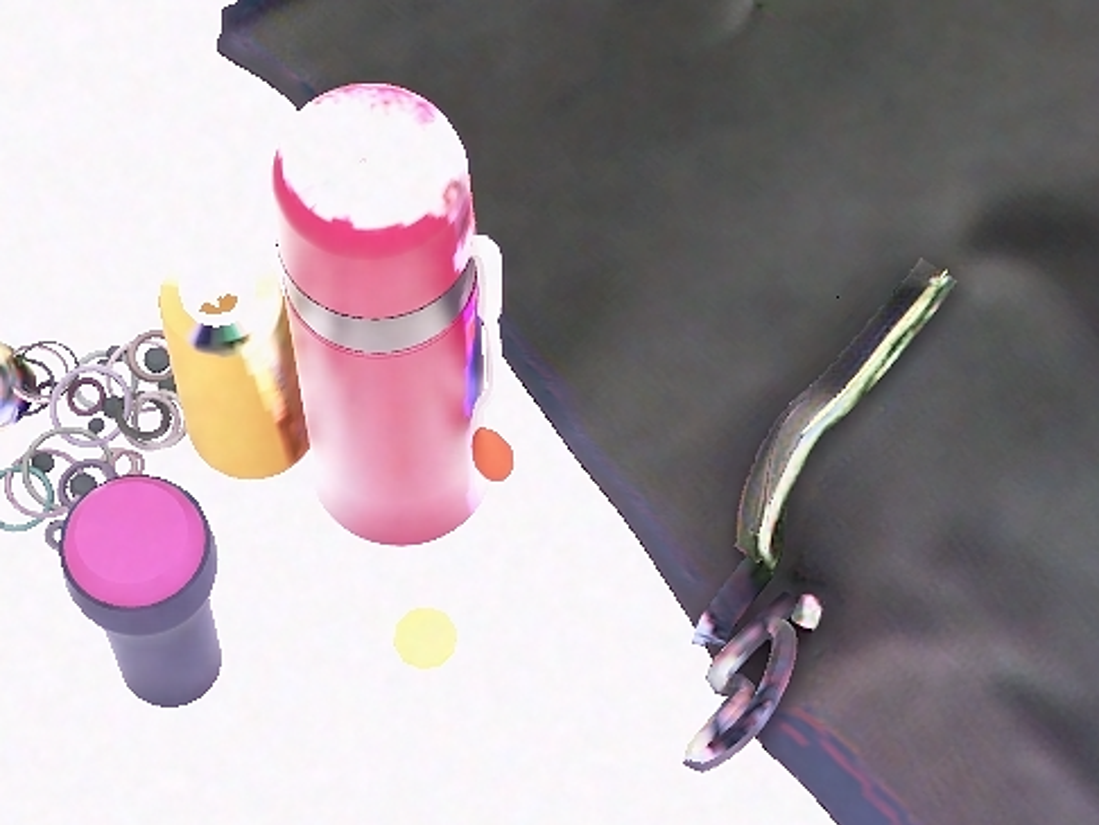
true distance the pink flask near (356, 376) to the dark container near (157, 606): 0.1 metres
the small yellow disc range from camera: 1.3 metres
